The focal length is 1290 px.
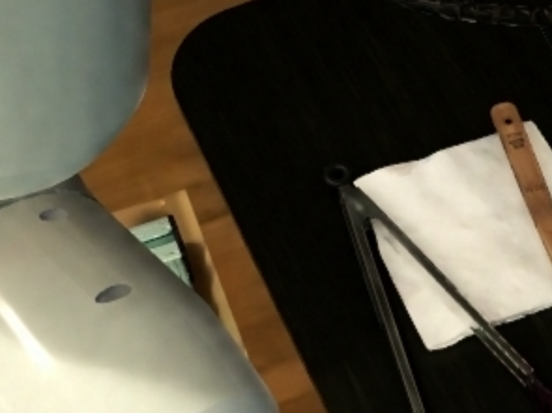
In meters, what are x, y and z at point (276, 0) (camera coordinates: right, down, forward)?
(0.000, -0.185, 1.174)

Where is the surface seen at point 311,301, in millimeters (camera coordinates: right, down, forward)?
(27, 73, 992)

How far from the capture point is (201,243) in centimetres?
96.7

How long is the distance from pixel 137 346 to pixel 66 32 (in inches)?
4.87

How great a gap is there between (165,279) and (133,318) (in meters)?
0.031

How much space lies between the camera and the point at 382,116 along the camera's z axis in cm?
108.8

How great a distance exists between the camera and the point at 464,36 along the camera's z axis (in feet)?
3.709

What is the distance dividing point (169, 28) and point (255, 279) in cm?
51.4

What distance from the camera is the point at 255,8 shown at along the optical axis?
1171mm

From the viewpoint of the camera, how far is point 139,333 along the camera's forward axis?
17.24 inches

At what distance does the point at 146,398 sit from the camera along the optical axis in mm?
425

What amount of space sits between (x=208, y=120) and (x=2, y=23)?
0.762 metres

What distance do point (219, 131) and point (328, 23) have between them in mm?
149

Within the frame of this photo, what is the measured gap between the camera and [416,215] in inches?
40.12

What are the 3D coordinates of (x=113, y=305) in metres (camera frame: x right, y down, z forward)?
(-0.055, 0.034, 0.443)

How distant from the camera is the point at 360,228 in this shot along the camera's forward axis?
1003 millimetres

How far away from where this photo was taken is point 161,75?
210.3cm

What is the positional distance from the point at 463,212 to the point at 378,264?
0.263 ft
